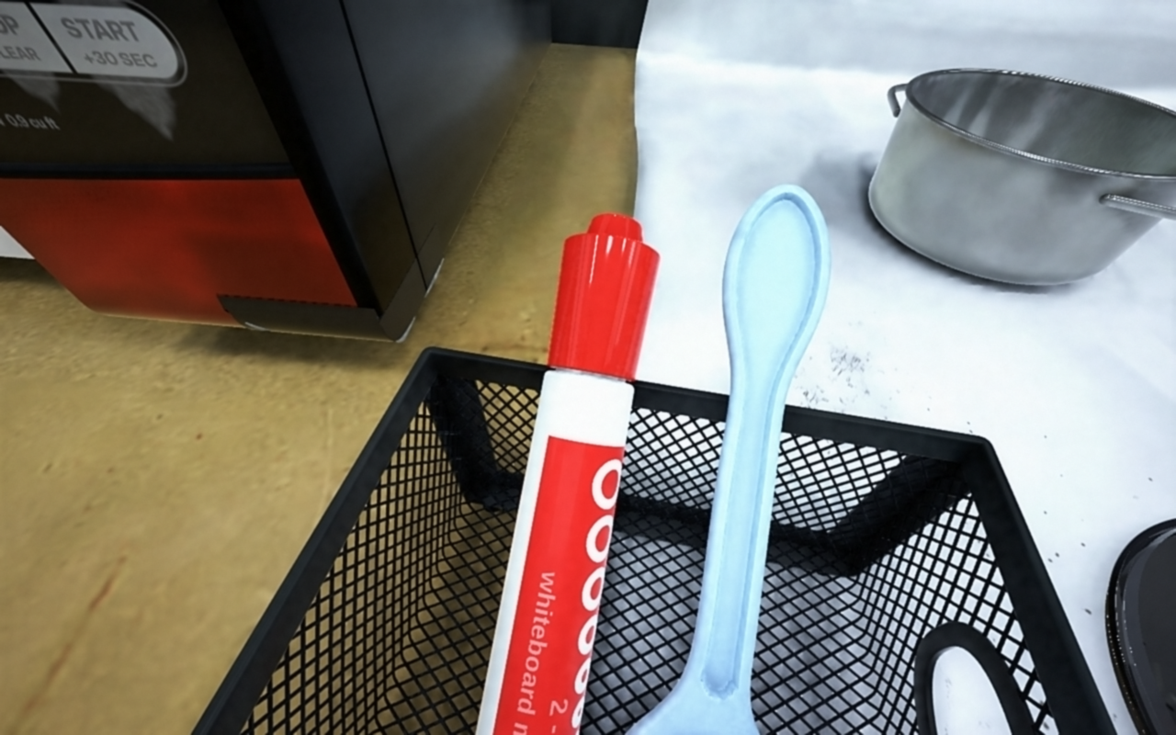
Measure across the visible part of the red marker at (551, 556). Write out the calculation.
True span ≈ 1.6 cm
Endpoints: (510, 549), (605, 567)
Span in pixels = √((605 - 510)² + (567 - 549)²) = 97 px
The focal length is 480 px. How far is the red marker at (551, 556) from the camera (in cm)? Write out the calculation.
Distance = focal length · true span / span in pixels = 480 · 1.6 / 97 = 7.9 cm
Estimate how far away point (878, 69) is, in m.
0.39
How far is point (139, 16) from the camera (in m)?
0.09
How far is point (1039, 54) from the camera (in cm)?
36.7
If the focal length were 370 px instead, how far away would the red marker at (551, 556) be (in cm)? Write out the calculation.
Distance = focal length · true span / span in pixels = 370 · 1.6 / 97 = 6.1 cm
